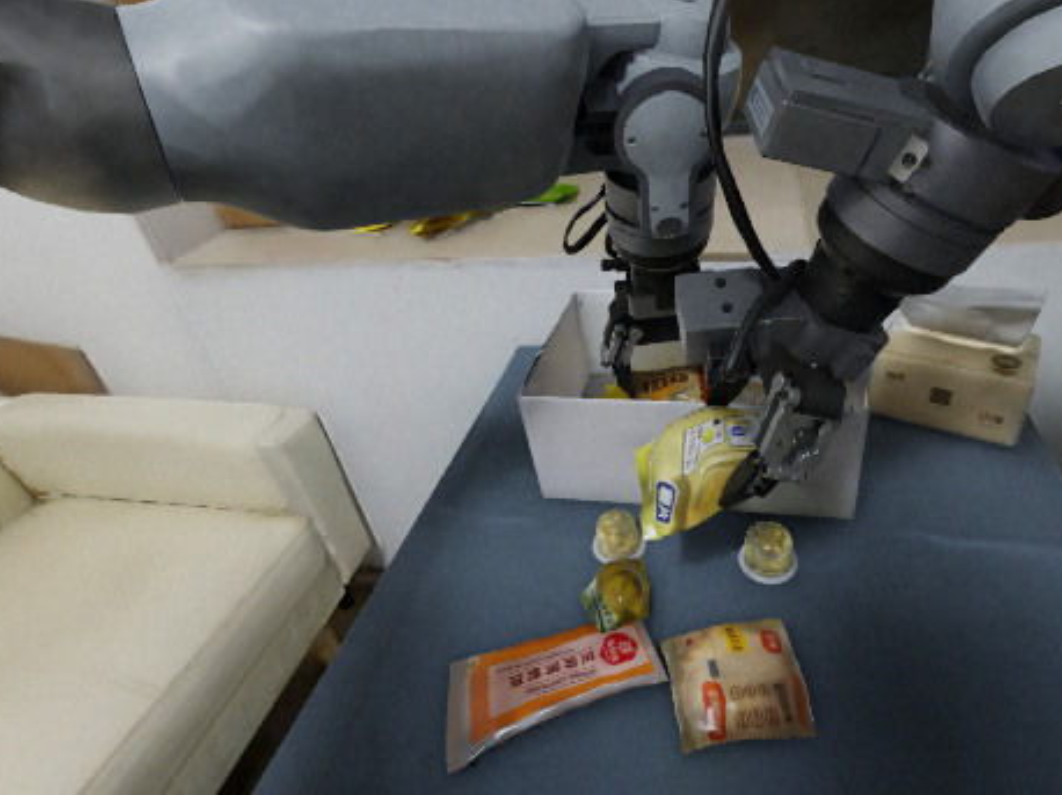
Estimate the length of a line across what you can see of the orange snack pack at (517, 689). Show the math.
Physical span ≈ 15.1 cm
Endpoints: (447, 719), (648, 635)
Apparent span = √((648 − 447)² + (719 − 635)²) = 218 px
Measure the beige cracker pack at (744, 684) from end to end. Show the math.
Physical span ≈ 8.9 cm
Endpoints: (672, 699), (799, 674)
Apparent span = √((799 − 672)² + (699 − 674)²) = 129 px
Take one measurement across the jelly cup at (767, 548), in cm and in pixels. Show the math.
Physical span ≈ 5.0 cm
Endpoints: (767, 521), (767, 584)
Apparent span = 584 − 521 = 63 px
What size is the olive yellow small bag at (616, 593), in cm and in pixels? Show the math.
Physical span ≈ 5.4 cm
Endpoints: (584, 604), (649, 583)
Apparent span = √((649 − 584)² + (604 − 583)²) = 68 px
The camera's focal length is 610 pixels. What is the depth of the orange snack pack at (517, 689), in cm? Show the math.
Depth = focal length × physical span ÷ apparent span = 610 × 15.1 ÷ 218 = 42.3 cm
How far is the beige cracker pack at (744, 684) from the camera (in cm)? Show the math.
Depth = focal length × physical span ÷ apparent span = 610 × 8.9 ÷ 129 = 42.1 cm
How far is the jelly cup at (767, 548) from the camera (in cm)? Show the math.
Depth = focal length × physical span ÷ apparent span = 610 × 5.0 ÷ 63 = 48.4 cm
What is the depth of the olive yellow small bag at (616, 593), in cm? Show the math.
Depth = focal length × physical span ÷ apparent span = 610 × 5.4 ÷ 68 = 48.4 cm
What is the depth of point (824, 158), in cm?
23.8
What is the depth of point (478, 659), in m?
0.449
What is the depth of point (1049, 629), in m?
0.430
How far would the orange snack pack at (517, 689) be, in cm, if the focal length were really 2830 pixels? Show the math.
Depth = focal length × physical span ÷ apparent span = 2830 × 15.1 ÷ 218 = 196.0 cm
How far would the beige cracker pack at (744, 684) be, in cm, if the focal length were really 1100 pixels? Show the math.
Depth = focal length × physical span ÷ apparent span = 1100 × 8.9 ÷ 129 = 75.9 cm
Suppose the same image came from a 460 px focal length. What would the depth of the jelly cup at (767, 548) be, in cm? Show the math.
Depth = focal length × physical span ÷ apparent span = 460 × 5.0 ÷ 63 = 36.5 cm
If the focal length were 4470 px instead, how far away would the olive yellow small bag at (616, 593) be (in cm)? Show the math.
Depth = focal length × physical span ÷ apparent span = 4470 × 5.4 ÷ 68 = 355.0 cm
